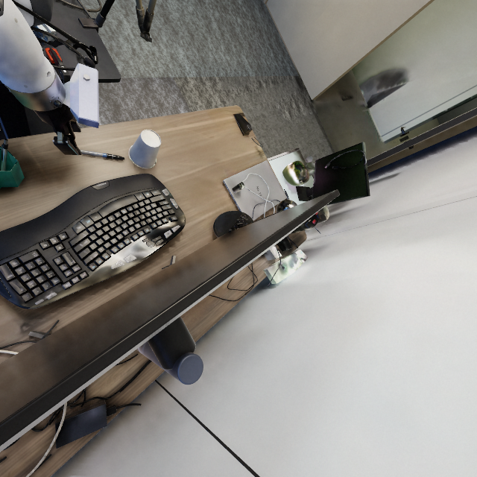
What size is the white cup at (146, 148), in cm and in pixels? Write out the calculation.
Actual span ≈ 12.7 cm
Edge pixels: (135, 165), (158, 134)
Apparent span = √((158 - 135)² + (165 - 134)²) = 39 px
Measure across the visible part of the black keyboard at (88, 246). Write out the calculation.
Actual span ≈ 23.6 cm
Edge pixels: (65, 200), (105, 280)
Apparent span = √((105 - 65)² + (280 - 200)²) = 89 px
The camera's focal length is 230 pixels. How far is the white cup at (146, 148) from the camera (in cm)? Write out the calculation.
Distance from the camera = focal length × actual span / apparent span = 230 × 12.7 / 39 = 74.9 cm
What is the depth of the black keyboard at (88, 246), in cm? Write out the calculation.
Distance from the camera = focal length × actual span / apparent span = 230 × 23.6 / 89 = 61.0 cm
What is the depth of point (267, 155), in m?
2.32
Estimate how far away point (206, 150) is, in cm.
93.8
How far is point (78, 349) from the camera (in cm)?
23.4
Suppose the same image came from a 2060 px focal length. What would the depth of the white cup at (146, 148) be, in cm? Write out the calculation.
Distance from the camera = focal length × actual span / apparent span = 2060 × 12.7 / 39 = 670.8 cm
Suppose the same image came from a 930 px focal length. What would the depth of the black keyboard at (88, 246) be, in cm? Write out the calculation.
Distance from the camera = focal length × actual span / apparent span = 930 × 23.6 / 89 = 246.6 cm
